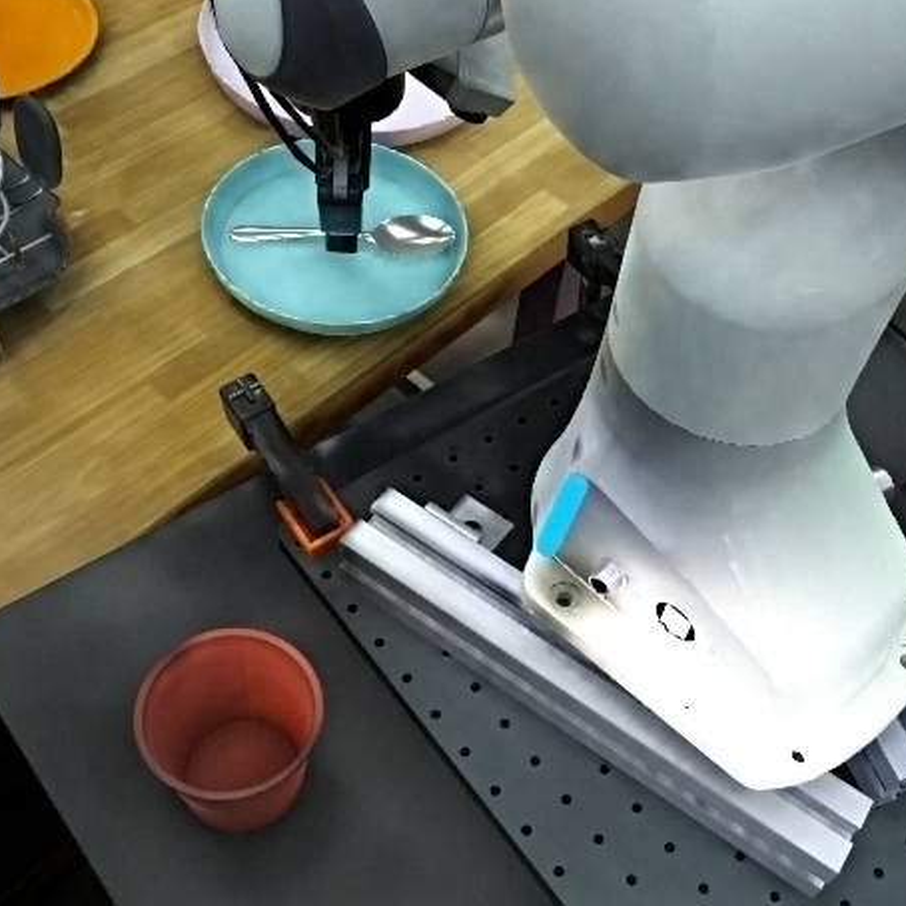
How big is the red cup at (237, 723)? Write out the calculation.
Actual span: about 8.9 cm
Edge pixels: (166, 652), (301, 787)
Span in the image = sqrt((301 - 166)^2 + (787 - 652)^2) = 191 px
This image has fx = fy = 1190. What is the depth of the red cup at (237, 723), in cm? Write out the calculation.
Depth = focal length * actual span / span in the image = 1190 * 8.9 / 191 = 55.5 cm
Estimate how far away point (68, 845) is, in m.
1.138
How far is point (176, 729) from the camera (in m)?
0.560
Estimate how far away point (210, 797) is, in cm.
49.8
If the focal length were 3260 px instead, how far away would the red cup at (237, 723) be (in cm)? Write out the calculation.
Depth = focal length * actual span / span in the image = 3260 * 8.9 / 191 = 151.9 cm
